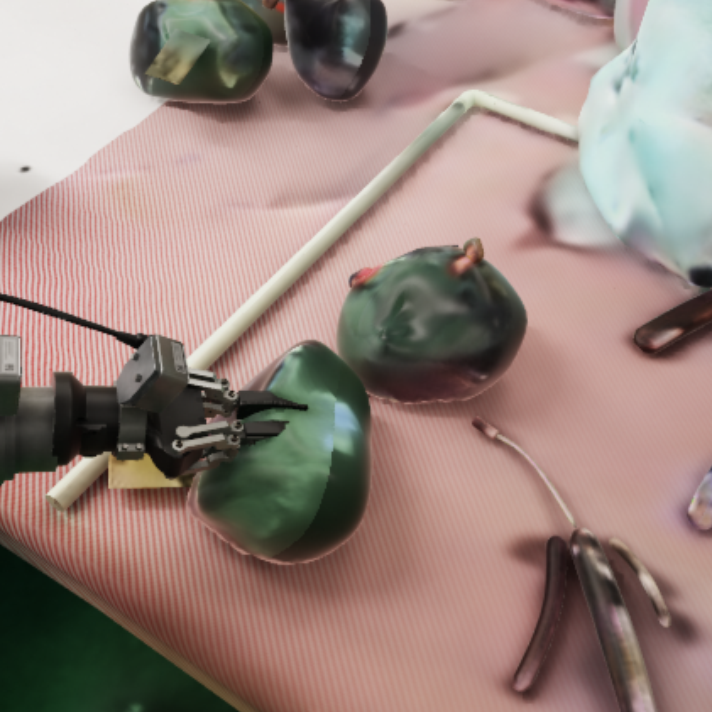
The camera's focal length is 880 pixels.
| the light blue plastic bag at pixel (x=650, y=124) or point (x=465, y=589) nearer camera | Point (x=465, y=589). |
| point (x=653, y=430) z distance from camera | 878 mm. |
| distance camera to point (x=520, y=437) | 863 mm. |
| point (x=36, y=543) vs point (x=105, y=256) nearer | Point (x=36, y=543). |
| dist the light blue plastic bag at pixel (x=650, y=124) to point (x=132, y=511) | 715 mm. |
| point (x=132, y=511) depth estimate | 786 mm. |
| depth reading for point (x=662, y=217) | 994 mm. |
